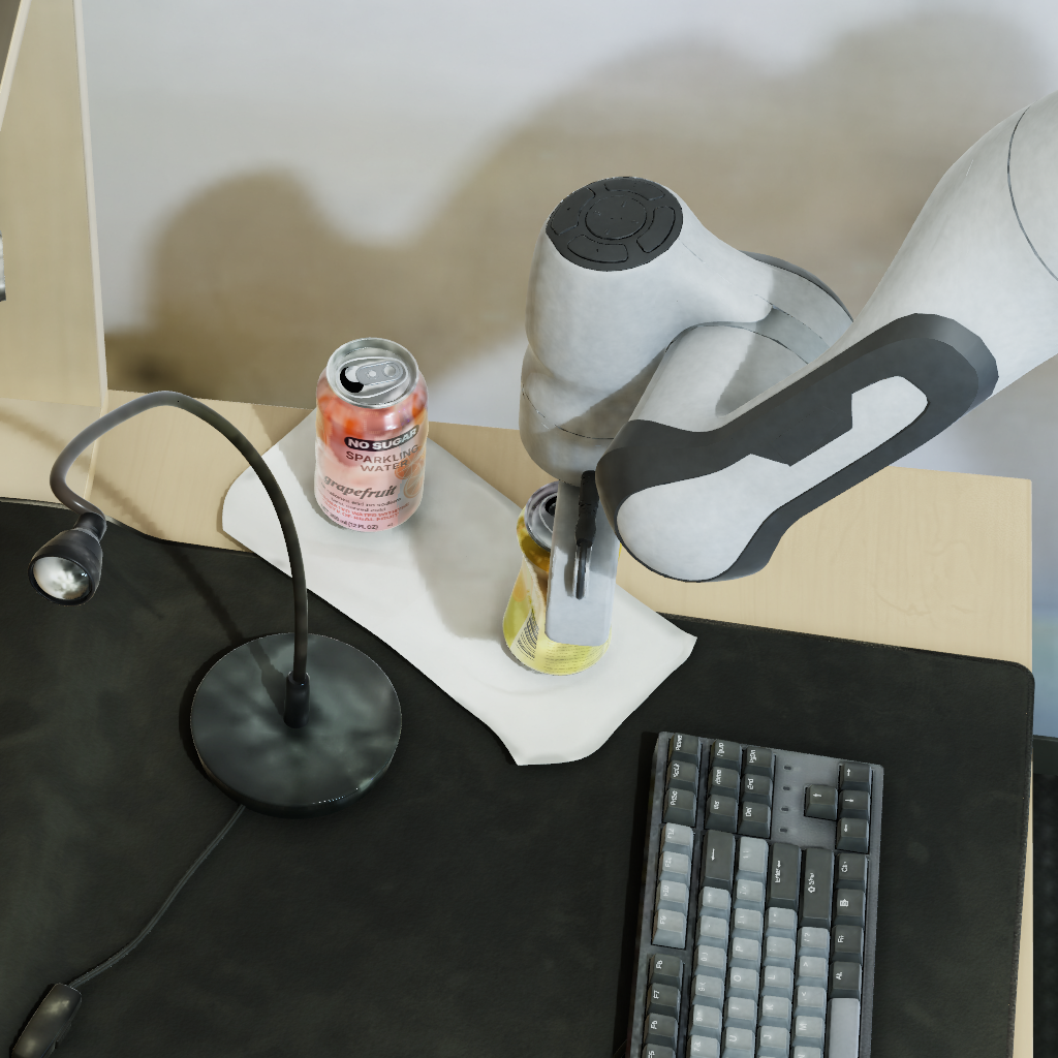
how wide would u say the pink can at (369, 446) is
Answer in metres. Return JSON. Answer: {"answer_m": 0.07}
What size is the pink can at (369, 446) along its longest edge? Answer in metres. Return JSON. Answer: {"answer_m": 0.12}
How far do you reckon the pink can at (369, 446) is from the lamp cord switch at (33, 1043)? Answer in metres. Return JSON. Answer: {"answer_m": 0.41}
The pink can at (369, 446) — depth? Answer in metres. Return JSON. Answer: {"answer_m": 2.22}
